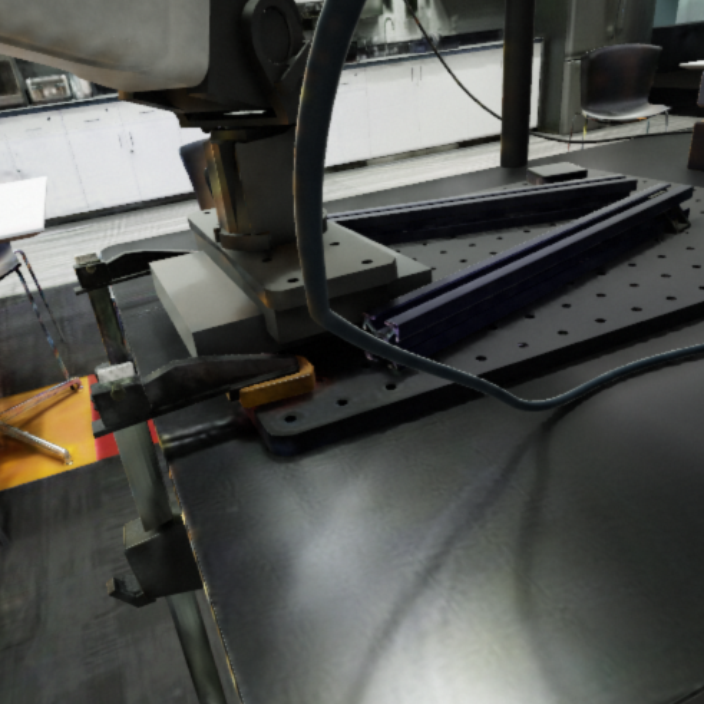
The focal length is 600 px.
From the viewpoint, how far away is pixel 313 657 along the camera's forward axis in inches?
6.78

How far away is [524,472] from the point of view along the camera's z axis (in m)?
0.24

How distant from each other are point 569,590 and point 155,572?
19.9 cm

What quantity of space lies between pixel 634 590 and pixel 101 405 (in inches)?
8.27

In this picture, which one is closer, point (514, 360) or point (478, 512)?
point (478, 512)

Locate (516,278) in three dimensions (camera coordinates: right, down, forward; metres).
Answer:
(0.091, -0.040, 0.341)

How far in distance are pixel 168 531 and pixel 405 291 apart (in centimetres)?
18.0

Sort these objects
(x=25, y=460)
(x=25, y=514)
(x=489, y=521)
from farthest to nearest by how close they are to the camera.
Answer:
(x=25, y=460) > (x=25, y=514) > (x=489, y=521)

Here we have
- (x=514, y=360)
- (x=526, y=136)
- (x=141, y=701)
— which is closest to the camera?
(x=514, y=360)

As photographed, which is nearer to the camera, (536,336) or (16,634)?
(536,336)

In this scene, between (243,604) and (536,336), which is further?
(536,336)

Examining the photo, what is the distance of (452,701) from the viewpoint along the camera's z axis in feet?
0.52

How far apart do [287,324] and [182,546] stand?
0.12 meters

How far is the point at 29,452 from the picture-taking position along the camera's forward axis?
1868 millimetres

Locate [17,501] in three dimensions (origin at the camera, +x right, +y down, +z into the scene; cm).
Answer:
(-94.4, 42.1, 165.8)

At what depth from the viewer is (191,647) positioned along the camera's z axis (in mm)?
325

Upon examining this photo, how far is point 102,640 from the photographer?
4.030ft

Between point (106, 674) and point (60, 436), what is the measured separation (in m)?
0.98

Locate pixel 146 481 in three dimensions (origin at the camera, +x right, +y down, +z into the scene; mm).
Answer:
(-97, 61, 280)

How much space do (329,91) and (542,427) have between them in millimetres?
216

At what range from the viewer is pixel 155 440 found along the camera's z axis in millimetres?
1868

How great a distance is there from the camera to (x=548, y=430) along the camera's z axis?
262 mm

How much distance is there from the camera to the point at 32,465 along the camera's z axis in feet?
5.92
